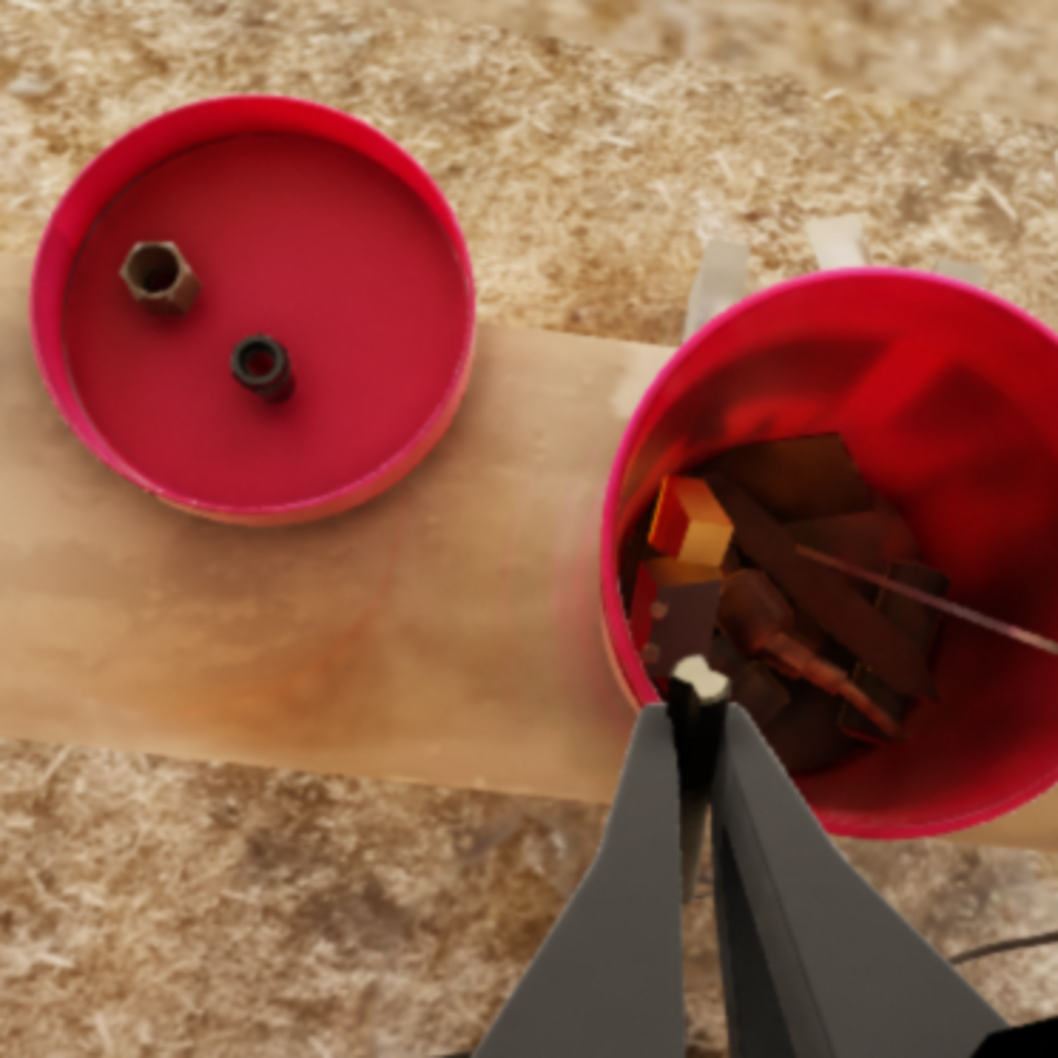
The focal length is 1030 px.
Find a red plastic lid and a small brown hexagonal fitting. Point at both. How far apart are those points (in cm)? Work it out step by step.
Red plastic lid: pixel (143, 391), depth ≈ 29.1 cm
Small brown hexagonal fitting: pixel (149, 260), depth ≈ 28.8 cm
Gap in the image plane ≈ 3.6 cm
Depth gap = 29.1 − 28.8 = 0.3 cm
Total distance = √(gap in the image plane² + depth gap²) = √(3.6² + 0.3²) = 3.6 cm
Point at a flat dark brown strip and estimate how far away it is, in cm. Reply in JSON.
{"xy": [803, 573], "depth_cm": 28.3}
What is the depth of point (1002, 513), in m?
0.261
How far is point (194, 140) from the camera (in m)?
0.297
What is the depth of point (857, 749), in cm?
29.4
